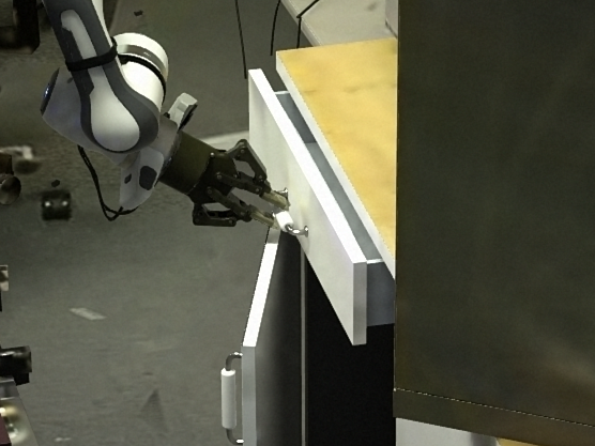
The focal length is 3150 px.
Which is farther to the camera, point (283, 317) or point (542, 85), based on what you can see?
point (283, 317)

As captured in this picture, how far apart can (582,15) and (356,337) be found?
34.21 inches

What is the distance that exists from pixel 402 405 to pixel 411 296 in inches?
5.62

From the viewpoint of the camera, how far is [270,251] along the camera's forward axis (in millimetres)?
4264

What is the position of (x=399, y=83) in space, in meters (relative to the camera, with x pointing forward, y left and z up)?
(3.386, -0.110, 0.149)

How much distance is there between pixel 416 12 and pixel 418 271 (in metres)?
0.311

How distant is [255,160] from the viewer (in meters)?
4.218

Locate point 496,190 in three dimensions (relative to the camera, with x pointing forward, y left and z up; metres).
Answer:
(3.399, -0.214, 0.035)

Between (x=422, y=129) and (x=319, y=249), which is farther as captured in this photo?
(x=319, y=249)

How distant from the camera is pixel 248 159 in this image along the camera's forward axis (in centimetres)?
421.6

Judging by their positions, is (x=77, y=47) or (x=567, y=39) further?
(x=77, y=47)

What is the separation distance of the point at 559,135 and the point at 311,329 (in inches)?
54.64

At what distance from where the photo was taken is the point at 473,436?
12.192 ft

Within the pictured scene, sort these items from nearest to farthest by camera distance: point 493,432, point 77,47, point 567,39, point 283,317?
point 567,39, point 493,432, point 77,47, point 283,317

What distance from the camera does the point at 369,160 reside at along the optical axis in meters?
4.164

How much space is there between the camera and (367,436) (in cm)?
479.0

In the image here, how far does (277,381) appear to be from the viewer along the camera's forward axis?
4363 mm

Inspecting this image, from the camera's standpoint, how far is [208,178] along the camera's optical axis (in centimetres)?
422.7

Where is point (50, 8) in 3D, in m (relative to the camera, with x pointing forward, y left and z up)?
(3.972, 0.310, 0.271)

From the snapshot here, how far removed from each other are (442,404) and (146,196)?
74.9 cm

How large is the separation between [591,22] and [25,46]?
2670mm

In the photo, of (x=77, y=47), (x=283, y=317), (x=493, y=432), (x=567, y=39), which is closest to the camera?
(x=567, y=39)

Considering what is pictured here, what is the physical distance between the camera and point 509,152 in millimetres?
3372
